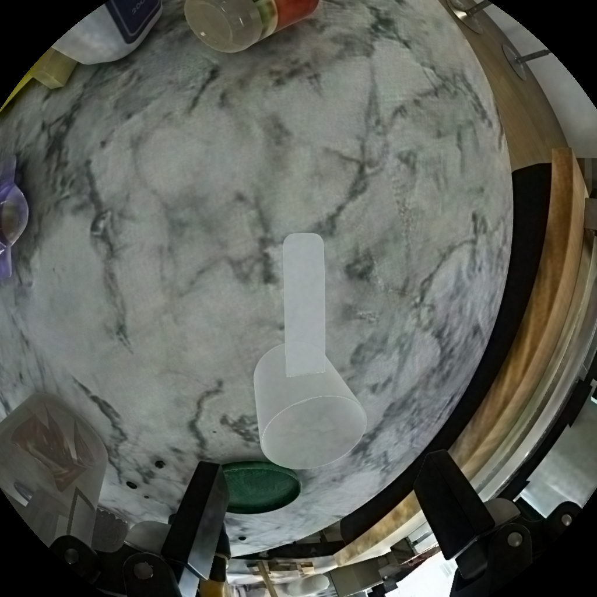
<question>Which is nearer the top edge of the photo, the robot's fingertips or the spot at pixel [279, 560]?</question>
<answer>The robot's fingertips</answer>
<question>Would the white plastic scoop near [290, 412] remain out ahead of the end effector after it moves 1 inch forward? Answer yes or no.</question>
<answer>Yes</answer>
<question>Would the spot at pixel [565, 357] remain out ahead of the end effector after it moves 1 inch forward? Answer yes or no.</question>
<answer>Yes</answer>
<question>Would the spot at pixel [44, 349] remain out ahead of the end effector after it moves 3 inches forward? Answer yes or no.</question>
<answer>No</answer>
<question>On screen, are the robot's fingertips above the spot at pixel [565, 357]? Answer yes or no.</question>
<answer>No</answer>
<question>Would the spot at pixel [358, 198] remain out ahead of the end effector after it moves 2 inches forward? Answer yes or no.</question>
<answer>Yes</answer>
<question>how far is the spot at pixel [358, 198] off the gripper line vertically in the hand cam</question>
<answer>4.0 inches up</answer>
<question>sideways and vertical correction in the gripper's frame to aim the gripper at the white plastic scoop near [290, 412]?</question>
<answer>0.6 inches to the left, then 0.7 inches down</answer>
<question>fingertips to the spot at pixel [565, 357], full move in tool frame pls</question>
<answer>10.5 inches to the right, then 0.4 inches down, then 2.5 inches forward</answer>
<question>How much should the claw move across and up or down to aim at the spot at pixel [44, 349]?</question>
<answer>6.9 inches to the left, then 0.9 inches up</answer>
